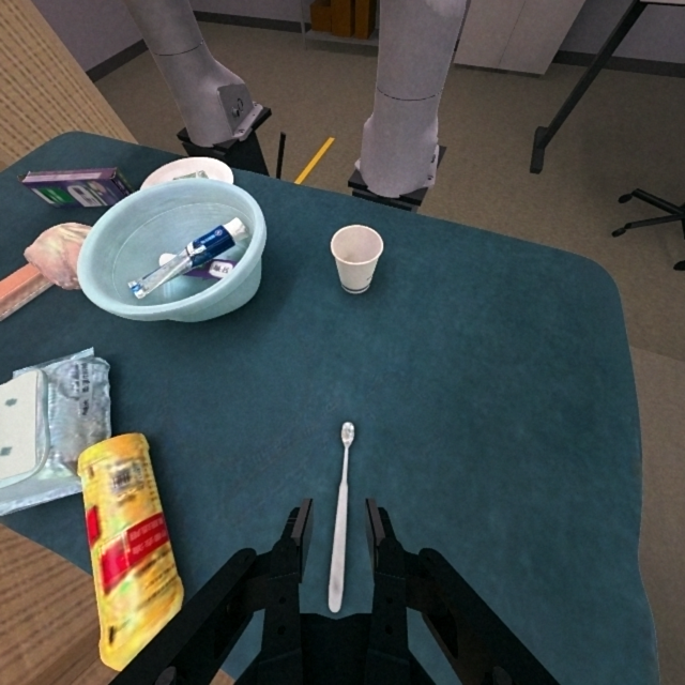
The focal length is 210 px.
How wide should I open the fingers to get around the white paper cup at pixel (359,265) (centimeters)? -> It's about 7 centimeters across.
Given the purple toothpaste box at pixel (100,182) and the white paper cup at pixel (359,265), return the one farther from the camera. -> The purple toothpaste box is farther.
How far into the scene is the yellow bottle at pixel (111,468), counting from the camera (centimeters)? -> The camera is 23 centimeters from the yellow bottle at pixel (111,468).
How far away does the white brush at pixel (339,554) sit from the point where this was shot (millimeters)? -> About 236 millimeters from the camera.
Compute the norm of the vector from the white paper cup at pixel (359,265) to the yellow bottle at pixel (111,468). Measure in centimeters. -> About 38 centimeters.
